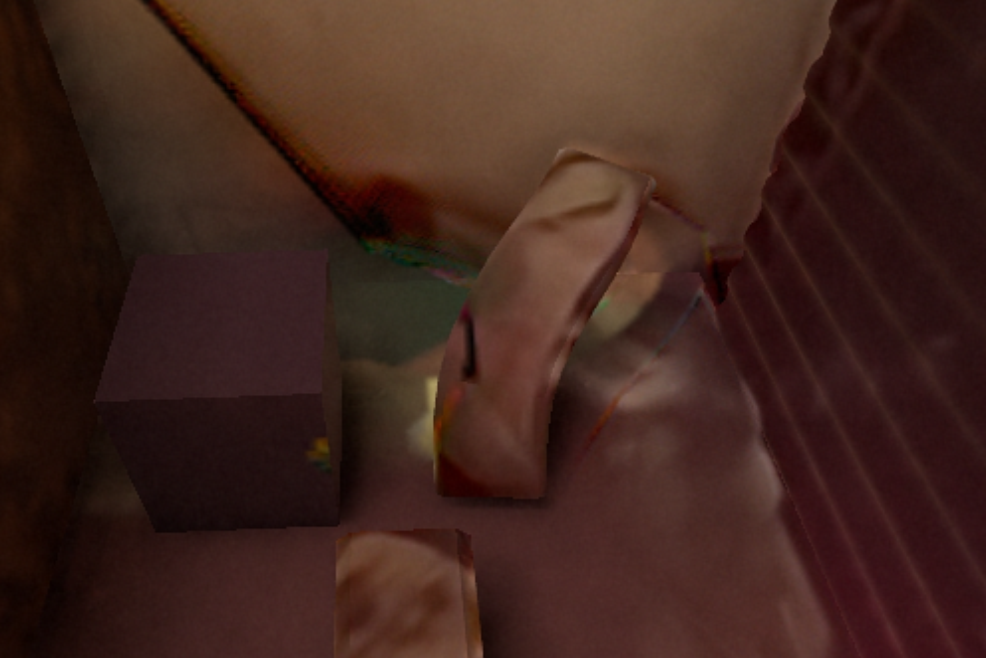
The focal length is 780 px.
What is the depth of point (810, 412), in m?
0.25
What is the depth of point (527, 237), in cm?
26.5
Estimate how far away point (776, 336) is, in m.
0.27
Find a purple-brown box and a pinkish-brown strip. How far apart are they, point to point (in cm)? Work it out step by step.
Purple-brown box: pixel (245, 454), depth ≈ 22.6 cm
Pinkish-brown strip: pixel (497, 416), depth ≈ 25.0 cm
Gap in the image plane ≈ 7.6 cm
Depth gap = 25.0 - 22.6 = 2.4 cm
Total distance = √(gap in the image plane² + depth gap²) = √(7.6² + 2.4²) = 8.0 cm
